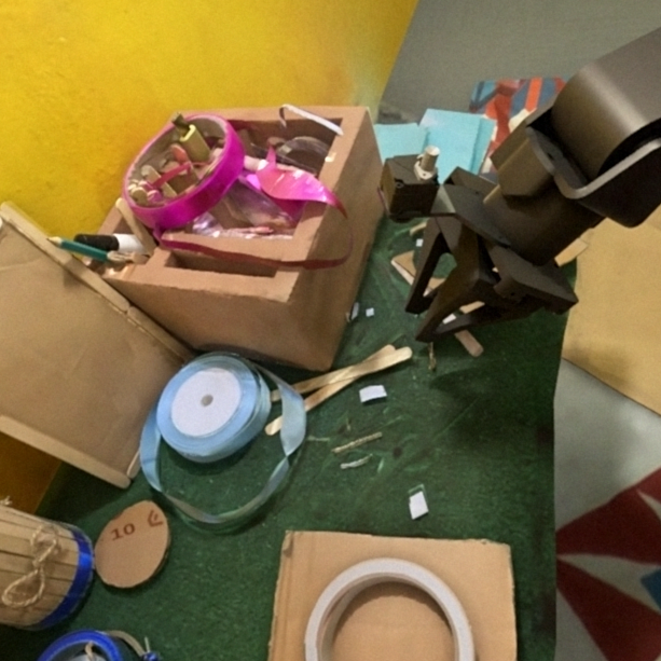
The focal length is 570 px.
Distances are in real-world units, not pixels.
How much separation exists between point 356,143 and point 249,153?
4.61 inches

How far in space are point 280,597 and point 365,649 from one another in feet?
0.21

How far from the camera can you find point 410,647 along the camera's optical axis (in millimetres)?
340

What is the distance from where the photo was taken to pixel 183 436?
443mm

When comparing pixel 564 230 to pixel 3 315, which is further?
pixel 3 315

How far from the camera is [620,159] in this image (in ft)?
0.95

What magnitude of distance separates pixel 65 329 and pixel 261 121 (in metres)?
0.24

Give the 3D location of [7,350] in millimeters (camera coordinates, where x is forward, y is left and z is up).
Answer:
(400, 225, -14)

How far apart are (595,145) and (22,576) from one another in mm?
425

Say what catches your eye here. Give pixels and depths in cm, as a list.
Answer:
- pink wrapped ring (234, 156): 45.1 cm
- stick-framed cardboard panel (0, 354): 39.7 cm
- craft stick (336, 375): 45.7 cm

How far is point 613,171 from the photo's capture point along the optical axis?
287 millimetres

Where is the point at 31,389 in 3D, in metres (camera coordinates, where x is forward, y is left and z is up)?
(0.409, 0.212, -0.042)

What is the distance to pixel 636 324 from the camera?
2.344ft

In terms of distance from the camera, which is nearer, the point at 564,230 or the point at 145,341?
the point at 564,230

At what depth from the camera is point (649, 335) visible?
70.2 centimetres

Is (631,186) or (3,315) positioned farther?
(3,315)

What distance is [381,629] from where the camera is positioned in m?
0.35

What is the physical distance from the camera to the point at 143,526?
427 mm
